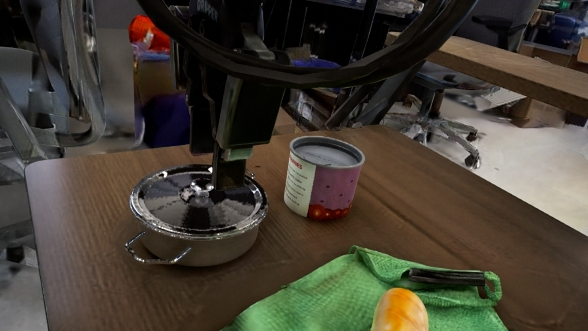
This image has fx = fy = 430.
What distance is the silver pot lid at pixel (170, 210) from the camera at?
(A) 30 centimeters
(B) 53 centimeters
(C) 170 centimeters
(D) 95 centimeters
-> A
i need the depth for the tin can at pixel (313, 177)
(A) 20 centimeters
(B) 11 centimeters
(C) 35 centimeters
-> C
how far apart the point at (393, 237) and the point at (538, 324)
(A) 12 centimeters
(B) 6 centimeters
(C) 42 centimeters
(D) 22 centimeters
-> A
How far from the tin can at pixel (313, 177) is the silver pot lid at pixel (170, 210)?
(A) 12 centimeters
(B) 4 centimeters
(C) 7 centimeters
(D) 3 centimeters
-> A
